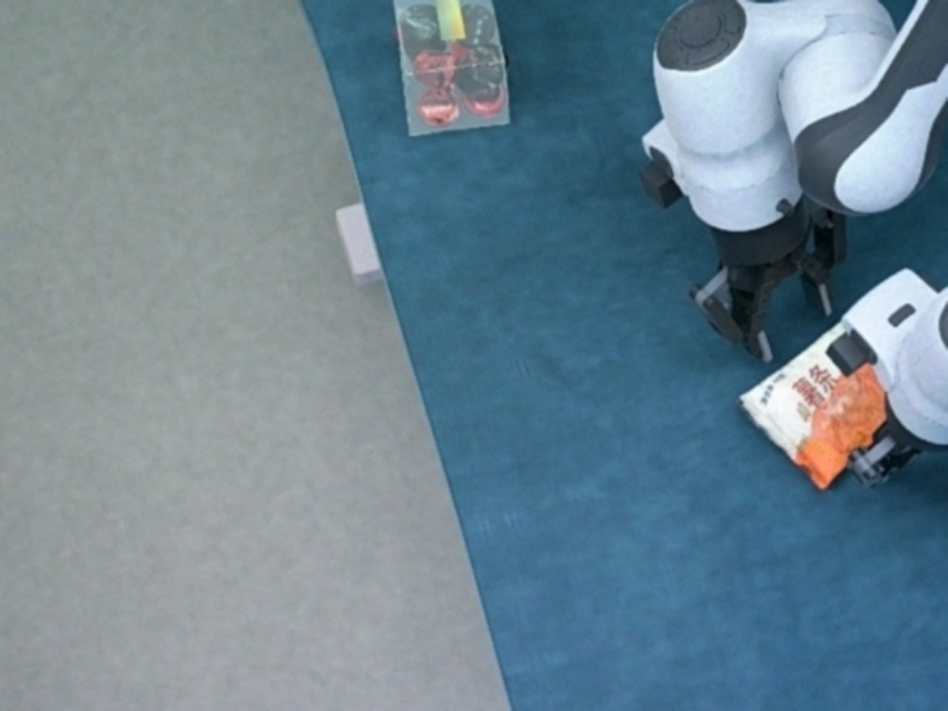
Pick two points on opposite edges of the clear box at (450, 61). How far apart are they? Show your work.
Physical size ≈ 8.1 cm
Edge pixels: (402, 68), (507, 55)
Apparent size = √((507 - 402)² + (68 - 55)²) = 106 px
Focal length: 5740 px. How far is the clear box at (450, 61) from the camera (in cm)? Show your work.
Distance = focal length × physical size / apparent size = 5740 × 8.1 / 106 = 438.6 cm
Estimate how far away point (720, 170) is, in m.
4.209
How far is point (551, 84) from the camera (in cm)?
452.1
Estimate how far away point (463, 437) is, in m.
4.401
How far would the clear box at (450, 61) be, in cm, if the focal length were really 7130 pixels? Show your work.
Distance = focal length × physical size / apparent size = 7130 × 8.1 / 106 = 544.8 cm
